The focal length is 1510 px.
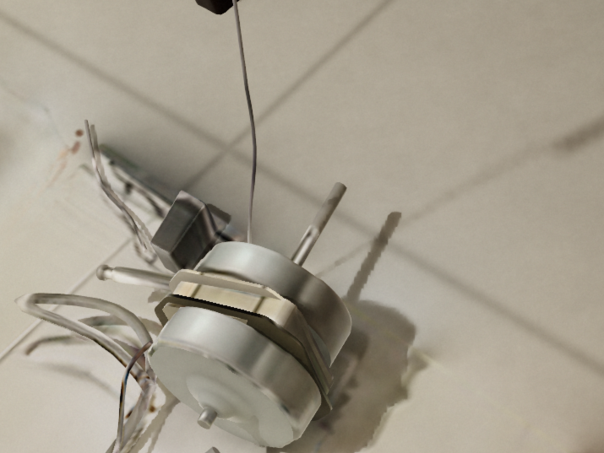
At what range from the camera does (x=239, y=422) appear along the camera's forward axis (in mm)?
789

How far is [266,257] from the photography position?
0.783 m

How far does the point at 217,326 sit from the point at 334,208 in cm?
12.4

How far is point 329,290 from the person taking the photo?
2.581 feet

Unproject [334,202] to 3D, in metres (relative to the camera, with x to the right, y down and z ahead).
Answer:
(0.018, -0.014, 0.849)

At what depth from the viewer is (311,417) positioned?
782 millimetres

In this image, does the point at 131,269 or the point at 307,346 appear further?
the point at 131,269

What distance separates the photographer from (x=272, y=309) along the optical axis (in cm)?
76.2

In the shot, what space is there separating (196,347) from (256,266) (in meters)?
0.056

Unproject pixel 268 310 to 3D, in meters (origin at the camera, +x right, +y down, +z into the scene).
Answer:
(-0.017, 0.043, 0.762)

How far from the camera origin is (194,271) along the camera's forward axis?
789 millimetres

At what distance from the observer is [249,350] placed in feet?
2.474

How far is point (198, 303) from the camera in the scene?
30.49 inches

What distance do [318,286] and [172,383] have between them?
94mm

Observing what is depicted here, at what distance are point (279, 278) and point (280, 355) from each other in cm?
4.2

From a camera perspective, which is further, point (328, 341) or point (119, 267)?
point (119, 267)

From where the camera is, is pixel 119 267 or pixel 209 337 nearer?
pixel 209 337
